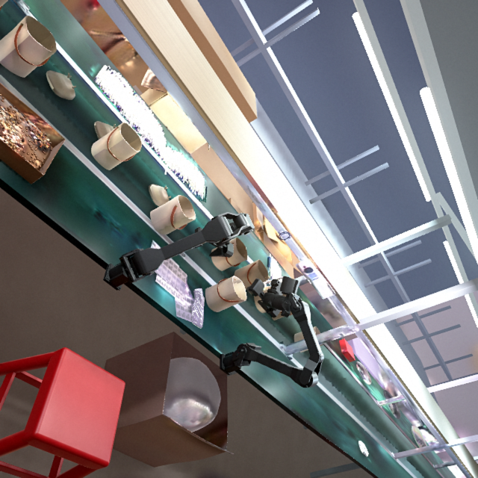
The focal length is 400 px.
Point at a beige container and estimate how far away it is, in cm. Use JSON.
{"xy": [178, 212], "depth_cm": 153.0}
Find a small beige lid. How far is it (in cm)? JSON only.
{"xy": [156, 191], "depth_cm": 166.7}
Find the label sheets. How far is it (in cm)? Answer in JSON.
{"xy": [178, 275], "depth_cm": 157.3}
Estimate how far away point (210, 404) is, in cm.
187.3
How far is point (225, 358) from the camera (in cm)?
157.9
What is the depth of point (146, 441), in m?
1.793
